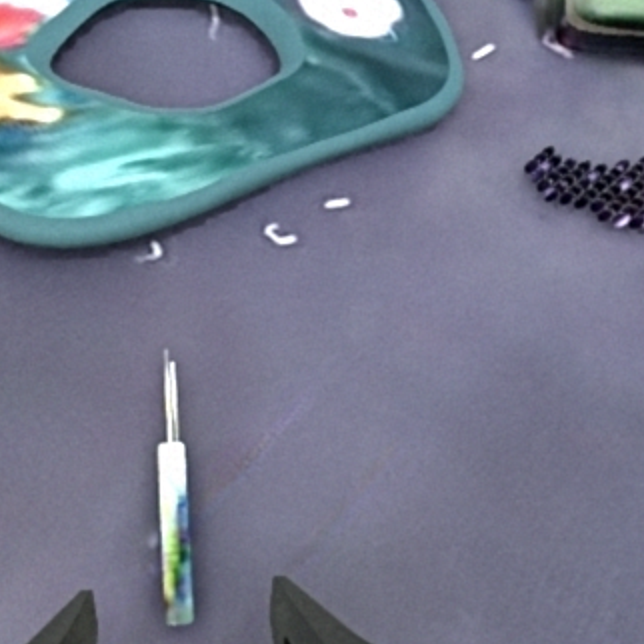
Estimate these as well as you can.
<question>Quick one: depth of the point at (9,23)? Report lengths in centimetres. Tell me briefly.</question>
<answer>About 29.4cm from the camera.</answer>
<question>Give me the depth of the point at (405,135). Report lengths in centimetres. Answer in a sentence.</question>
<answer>It's 31.0cm away.</answer>
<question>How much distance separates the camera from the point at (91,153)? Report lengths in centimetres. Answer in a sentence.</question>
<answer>That's 24.0cm.</answer>
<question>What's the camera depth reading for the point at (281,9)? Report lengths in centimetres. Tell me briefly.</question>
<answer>Approximately 34.0cm.</answer>
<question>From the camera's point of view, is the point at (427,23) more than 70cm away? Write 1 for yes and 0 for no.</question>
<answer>0</answer>
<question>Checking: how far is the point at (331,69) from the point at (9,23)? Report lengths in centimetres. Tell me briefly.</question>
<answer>About 18.2cm, straight-line.</answer>
